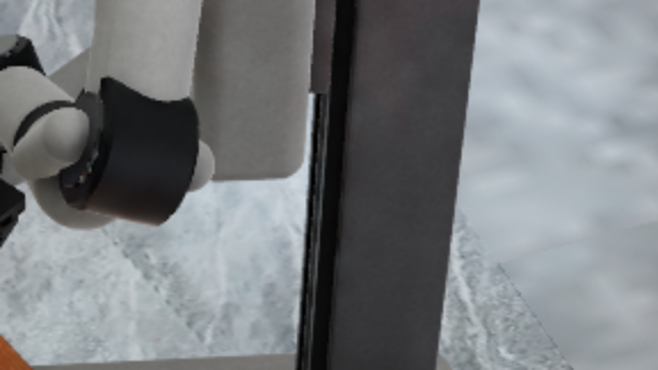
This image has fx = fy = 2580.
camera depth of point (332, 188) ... 217 centimeters
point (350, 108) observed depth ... 211 centimeters
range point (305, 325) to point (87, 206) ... 78 centimeters
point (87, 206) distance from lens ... 162 centimeters
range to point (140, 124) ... 161 centimeters
